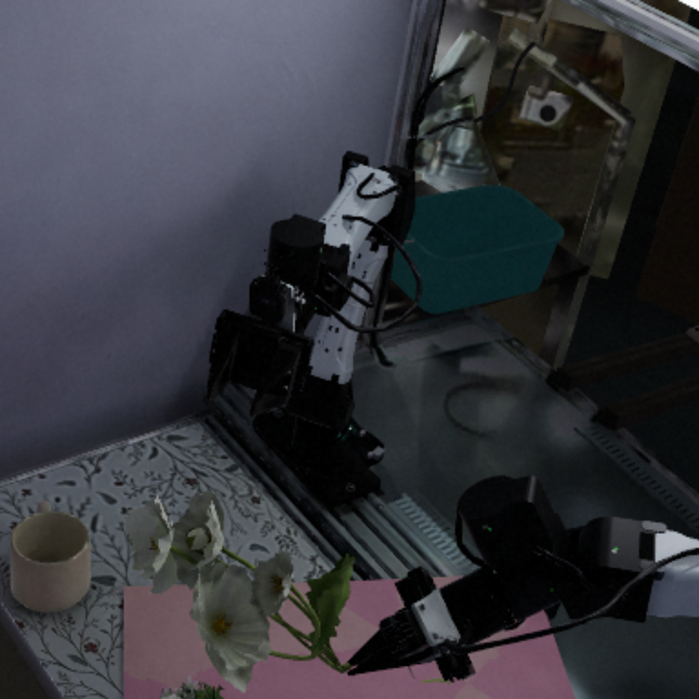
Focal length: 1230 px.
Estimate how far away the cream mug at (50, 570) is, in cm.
145.1
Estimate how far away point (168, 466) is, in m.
1.707
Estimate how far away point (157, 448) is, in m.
1.734
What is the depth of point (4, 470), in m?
1.713
